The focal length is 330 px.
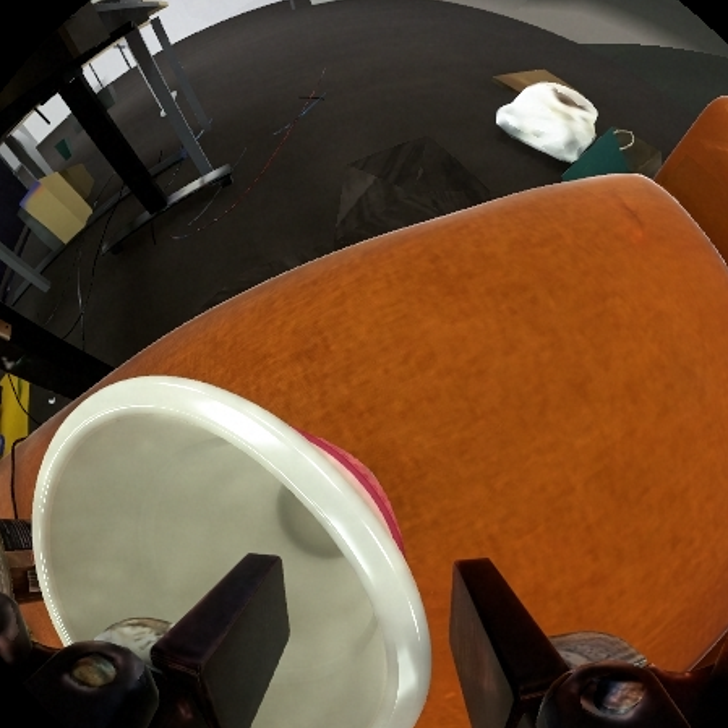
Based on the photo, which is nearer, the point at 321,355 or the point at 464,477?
the point at 464,477

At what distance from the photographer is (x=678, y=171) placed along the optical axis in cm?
22.6

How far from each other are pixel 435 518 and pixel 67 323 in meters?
1.503

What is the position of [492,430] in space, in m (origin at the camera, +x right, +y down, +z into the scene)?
(0.078, 0.041, 0.188)

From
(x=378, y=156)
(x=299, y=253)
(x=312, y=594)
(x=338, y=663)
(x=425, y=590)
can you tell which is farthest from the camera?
(x=378, y=156)

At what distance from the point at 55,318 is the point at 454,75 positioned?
2240 mm

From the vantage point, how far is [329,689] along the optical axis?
0.052 metres

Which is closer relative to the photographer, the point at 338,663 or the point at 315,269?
the point at 338,663

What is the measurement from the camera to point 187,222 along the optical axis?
0.986 m

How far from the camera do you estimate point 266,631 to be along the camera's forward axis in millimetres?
42

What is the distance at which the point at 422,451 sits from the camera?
19.0 cm

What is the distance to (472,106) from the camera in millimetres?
1049

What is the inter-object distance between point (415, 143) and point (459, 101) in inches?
18.03

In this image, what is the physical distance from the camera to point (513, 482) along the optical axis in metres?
0.176

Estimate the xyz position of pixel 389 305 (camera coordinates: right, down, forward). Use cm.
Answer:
(1.8, -4.1, 23.0)

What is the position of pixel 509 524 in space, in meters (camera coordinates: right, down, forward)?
(0.087, 0.097, 0.168)

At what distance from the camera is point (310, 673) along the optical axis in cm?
6.2

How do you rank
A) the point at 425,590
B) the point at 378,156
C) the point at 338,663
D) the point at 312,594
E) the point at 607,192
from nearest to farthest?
1. the point at 338,663
2. the point at 312,594
3. the point at 425,590
4. the point at 607,192
5. the point at 378,156

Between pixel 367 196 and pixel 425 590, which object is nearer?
pixel 425 590

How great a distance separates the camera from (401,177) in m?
0.897

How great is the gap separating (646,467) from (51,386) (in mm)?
738

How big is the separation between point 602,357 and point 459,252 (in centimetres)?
13.7

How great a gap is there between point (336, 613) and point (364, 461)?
0.335 feet
